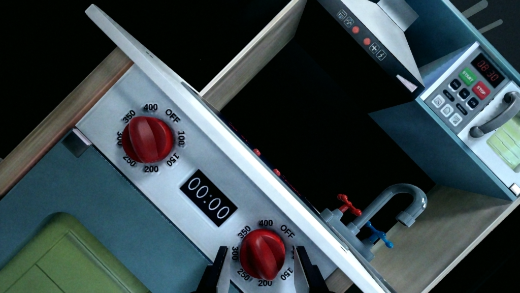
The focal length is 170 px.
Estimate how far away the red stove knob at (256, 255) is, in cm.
14.0
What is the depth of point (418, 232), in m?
0.35
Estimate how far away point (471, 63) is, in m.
0.27
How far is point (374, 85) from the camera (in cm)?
31.3
